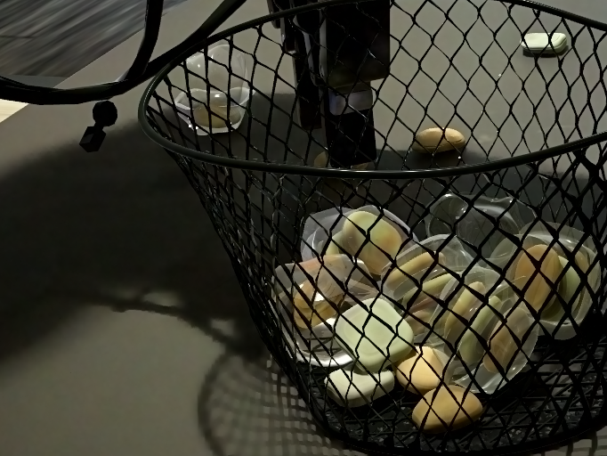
The depth of the spot at pixel (319,82) is 73.5 centimeters.
Comparing the black basket at (491,444) and the spot at pixel (174,286), the more distant object is the spot at pixel (174,286).
From the camera's viewpoint, the farther of the spot at pixel (326,434) and the spot at pixel (540,30) is the spot at pixel (540,30).
In camera coordinates, the spot at pixel (360,166) has a depth of 77.7 centimeters.
The camera sees the spot at pixel (26,114) at a depth of 91.2 centimeters.
